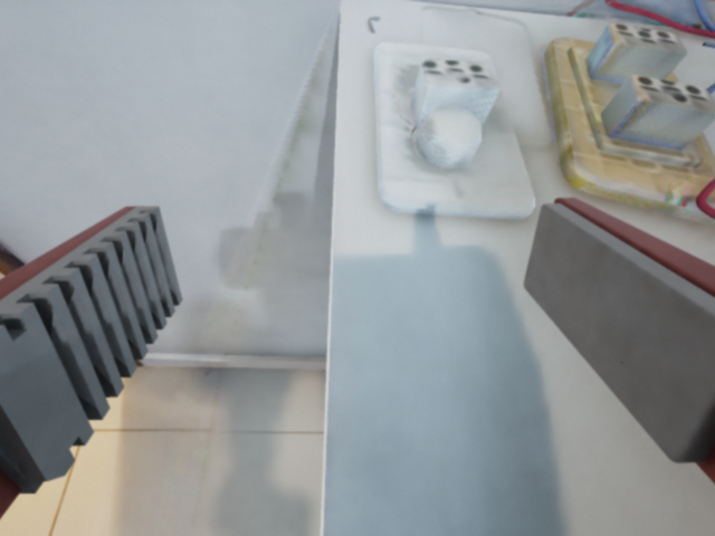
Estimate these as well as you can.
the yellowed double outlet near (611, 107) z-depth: 0.169 meters
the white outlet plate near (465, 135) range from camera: 0.148 meters
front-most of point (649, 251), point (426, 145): Point (649, 251)
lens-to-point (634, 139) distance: 0.168 meters
